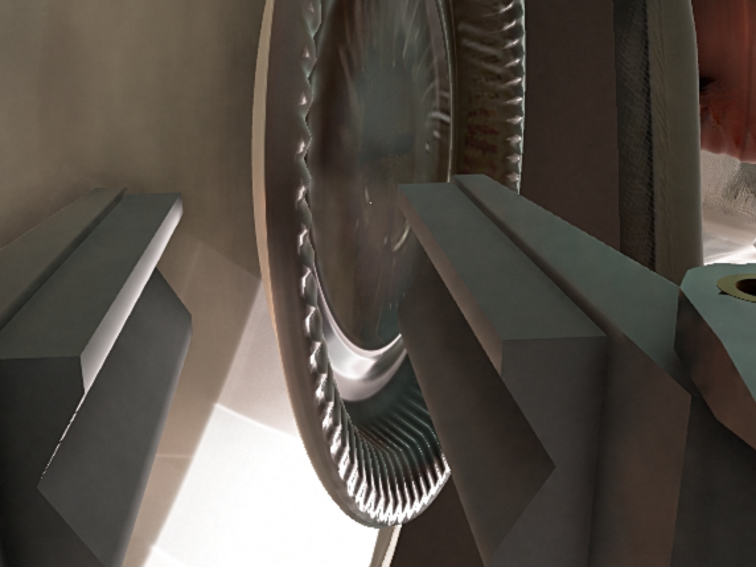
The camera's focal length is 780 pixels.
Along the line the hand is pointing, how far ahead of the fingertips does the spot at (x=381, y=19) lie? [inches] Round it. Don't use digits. Three inches
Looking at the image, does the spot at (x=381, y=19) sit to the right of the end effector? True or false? True
